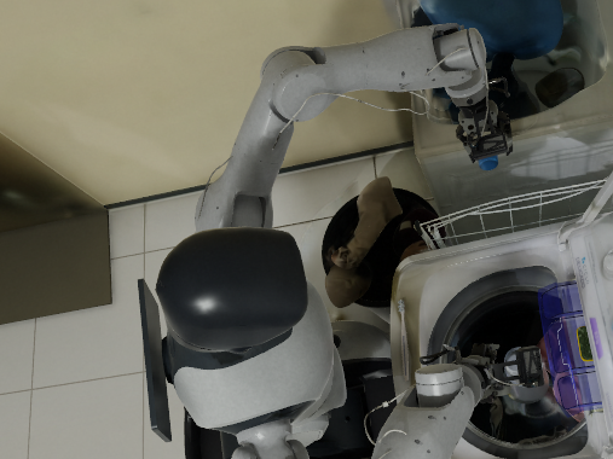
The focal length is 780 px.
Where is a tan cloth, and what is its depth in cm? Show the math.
Position in the image: (379, 191)
Edge pixels: (332, 260), (392, 188)
Size in pixels = sqrt((392 - 332)^2 + (260 - 188)^2) = 94 px
True size: about 27.8 cm
Distance = focal length * true size / size in pixels = 780 * 27.8 / 94 = 230.7 cm
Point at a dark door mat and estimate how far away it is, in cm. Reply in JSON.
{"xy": [86, 271], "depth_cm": 302.9}
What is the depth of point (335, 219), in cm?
234.7
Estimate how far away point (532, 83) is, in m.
2.32
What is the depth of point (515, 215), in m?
2.26
